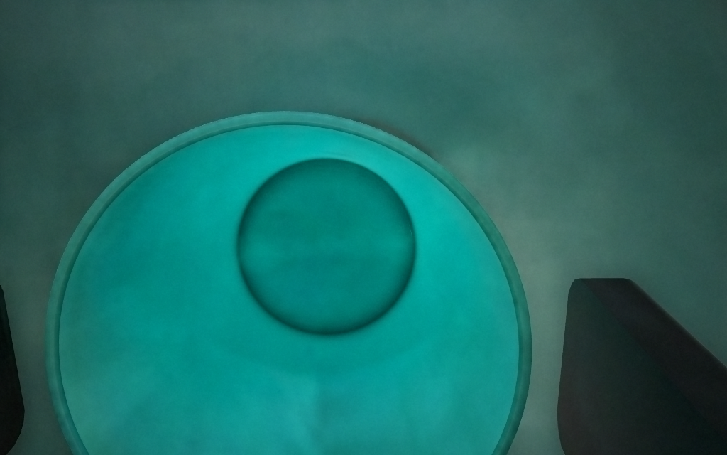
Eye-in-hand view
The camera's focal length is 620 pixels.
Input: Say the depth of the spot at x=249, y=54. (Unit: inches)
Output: approx. 4.6 inches
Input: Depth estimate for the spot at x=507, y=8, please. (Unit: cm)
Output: approx. 10.7 centimetres
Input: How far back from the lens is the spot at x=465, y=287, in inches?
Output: approx. 3.3 inches
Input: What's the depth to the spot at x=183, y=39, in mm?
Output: approx. 112 millimetres
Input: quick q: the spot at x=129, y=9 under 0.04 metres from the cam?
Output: no
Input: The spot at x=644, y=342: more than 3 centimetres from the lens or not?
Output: yes
